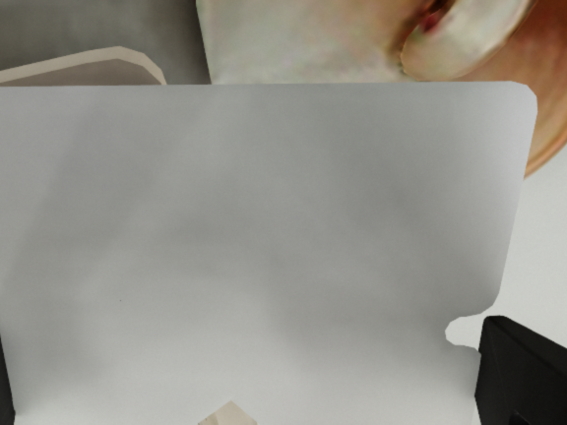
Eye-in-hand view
Pick the farther one: the white card seen at (296, 193) or pixel (563, 60). Answer in a sentence.
Answer: That would be pixel (563, 60).
Pick the farther one: pixel (125, 84) or pixel (343, 106). Answer in a sentence.
Answer: That would be pixel (125, 84).
Estimate the camera's range to pixel (27, 151). Give it in cm. Tell me briefly.
Answer: Estimated at 10.1 cm.
